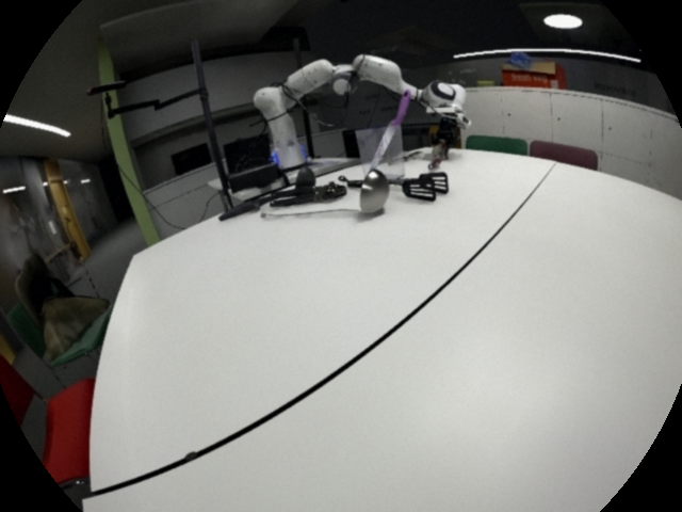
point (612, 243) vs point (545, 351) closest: point (545, 351)
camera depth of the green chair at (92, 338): 25.8 inches
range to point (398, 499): 3.8 inches
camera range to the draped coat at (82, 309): 29.5 inches
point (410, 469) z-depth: 4.5 inches
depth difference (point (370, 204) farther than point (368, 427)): 12.5 inches
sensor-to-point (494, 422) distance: 4.9 inches
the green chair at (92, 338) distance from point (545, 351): 54.2 inches
